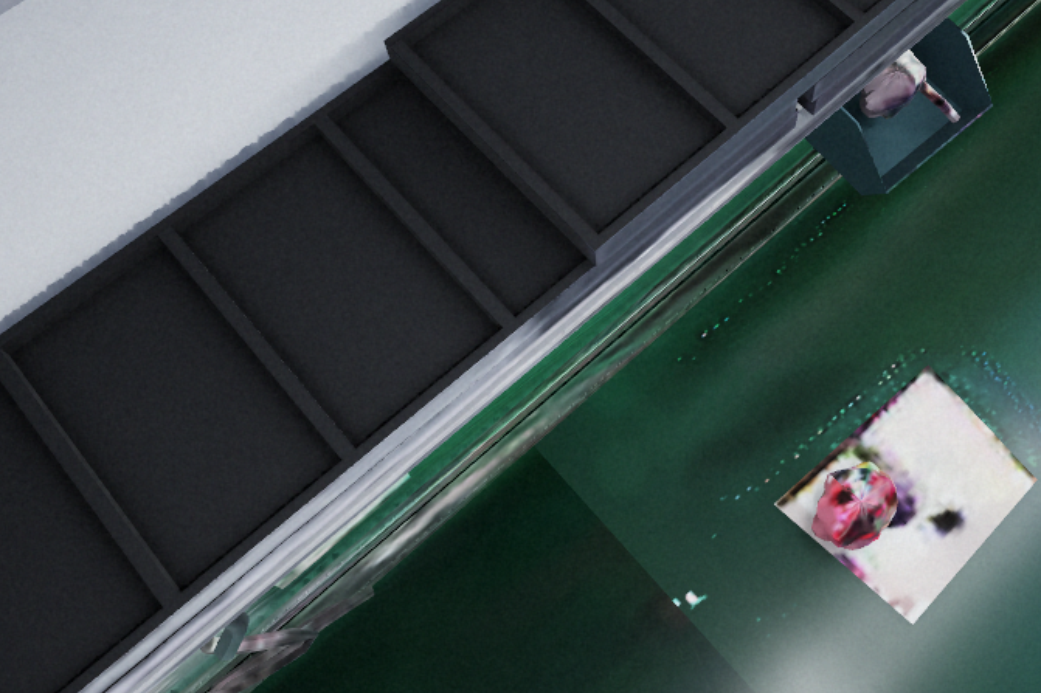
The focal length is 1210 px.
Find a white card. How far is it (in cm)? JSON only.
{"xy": [956, 478], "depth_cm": 118.0}
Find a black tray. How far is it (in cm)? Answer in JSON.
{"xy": [5, 606], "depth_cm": 60.2}
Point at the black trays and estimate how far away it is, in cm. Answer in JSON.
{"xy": [373, 478], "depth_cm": 65.4}
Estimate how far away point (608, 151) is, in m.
0.696
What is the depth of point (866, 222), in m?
1.303
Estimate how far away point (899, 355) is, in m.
1.237
